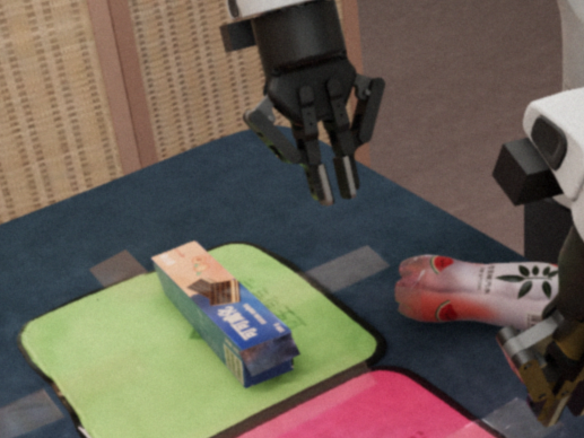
closer to camera (the spot at (156,3) vs the spot at (225,366))	The spot at (225,366).
deeper object, the spot at (167,84) vs the spot at (255,357)	The spot at (167,84).
viewer distance to the green mat located at (97,356)	110.2 cm.
spatial distance the spot at (255,357) to the green mat located at (97,356)	19.1 cm.
